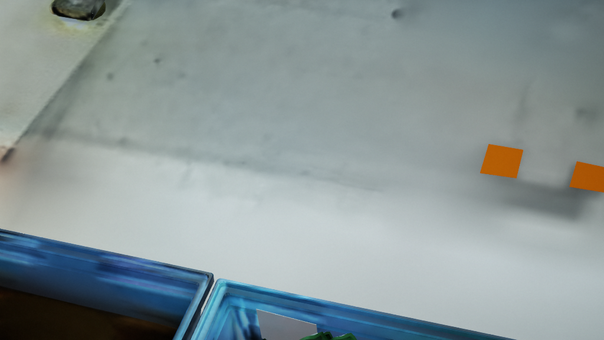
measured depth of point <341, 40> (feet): 6.3
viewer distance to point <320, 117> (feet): 6.0
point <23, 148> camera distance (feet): 5.9
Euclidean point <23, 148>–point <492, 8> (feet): 2.3
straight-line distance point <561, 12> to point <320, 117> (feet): 1.3
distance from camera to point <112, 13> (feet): 6.6
